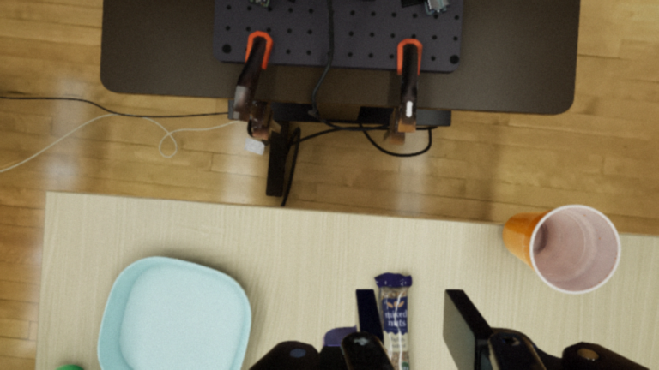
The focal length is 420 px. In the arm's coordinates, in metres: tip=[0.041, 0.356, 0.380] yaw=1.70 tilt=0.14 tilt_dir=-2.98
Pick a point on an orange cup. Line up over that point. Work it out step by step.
Orange cup: pixel (593, 250)
Where the gripper would land: (358, 219)
Error right in the image: about 0.254 m
Error up in the image: about -0.025 m
Image right, in the arm's axes = (cos(yaw), sin(yaw)) = (cos(1.70), sin(1.70)) = (-0.129, 0.992)
Image up, in the arm's axes = (-sin(yaw), cos(yaw)) = (-0.992, -0.129)
Move = error right * image right + error up * image up = 0.254 * (-0.129, 0.992) + (-0.025) * (-0.992, -0.129) = (-0.008, 0.255) m
New position = tip + move = (0.041, 0.356) + (-0.008, 0.255) = (0.033, 0.611) m
Length of the move = sqrt((-0.008)^2 + 0.255^2) = 0.255 m
Lined up already (within 0.02 m)? 0.255 >= 0.02, so no
